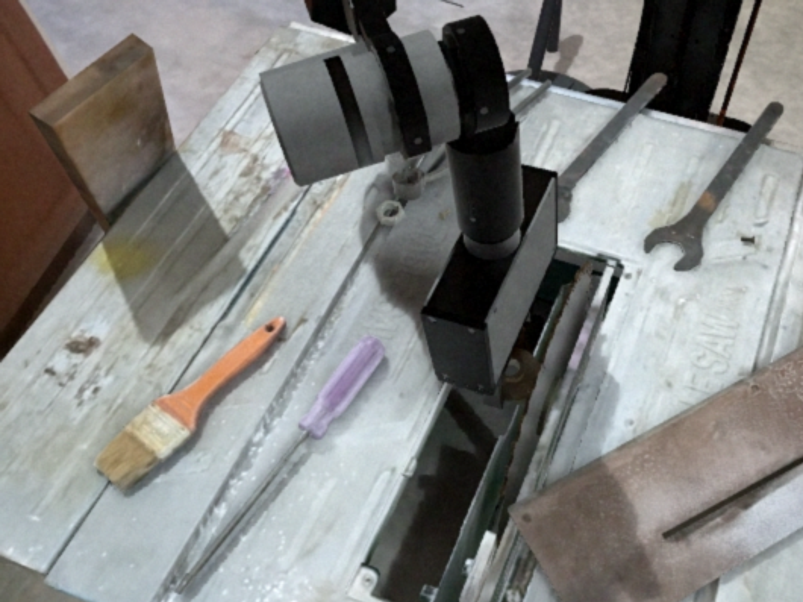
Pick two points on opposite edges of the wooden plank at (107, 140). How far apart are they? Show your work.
True size ≈ 10.3 cm
Opposite edges: (66, 171), (164, 98)
Size in the image = √((164 - 66)² + (171 - 98)²) = 122 px
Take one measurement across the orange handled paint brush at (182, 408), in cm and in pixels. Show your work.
True size ≈ 18.5 cm
Opposite edges: (106, 477), (284, 318)
Size in the image = √((284 - 106)² + (477 - 318)²) = 239 px
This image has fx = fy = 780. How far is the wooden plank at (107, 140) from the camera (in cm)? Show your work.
Distance from the camera = focal length × true size / size in the image = 780 × 10.3 / 122 = 65.9 cm
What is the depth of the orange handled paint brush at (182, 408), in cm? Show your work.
Distance from the camera = focal length × true size / size in the image = 780 × 18.5 / 239 = 60.4 cm
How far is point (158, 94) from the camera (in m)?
0.659
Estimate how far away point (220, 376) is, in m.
0.633
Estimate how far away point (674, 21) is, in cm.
120.5
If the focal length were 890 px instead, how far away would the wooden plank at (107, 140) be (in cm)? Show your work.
Distance from the camera = focal length × true size / size in the image = 890 × 10.3 / 122 = 75.1 cm
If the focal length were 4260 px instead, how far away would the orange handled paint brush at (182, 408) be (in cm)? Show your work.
Distance from the camera = focal length × true size / size in the image = 4260 × 18.5 / 239 = 329.7 cm
